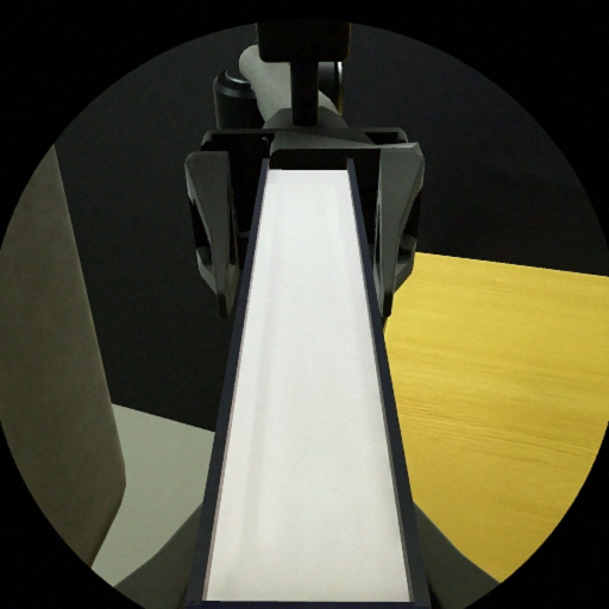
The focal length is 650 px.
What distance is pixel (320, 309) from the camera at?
14.0 centimeters
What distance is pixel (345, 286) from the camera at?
14.9 centimeters
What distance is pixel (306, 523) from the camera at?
9.2 centimeters
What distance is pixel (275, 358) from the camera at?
12.5 centimeters
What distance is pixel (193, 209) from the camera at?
31.5 centimeters
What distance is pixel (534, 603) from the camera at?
1.6 centimeters
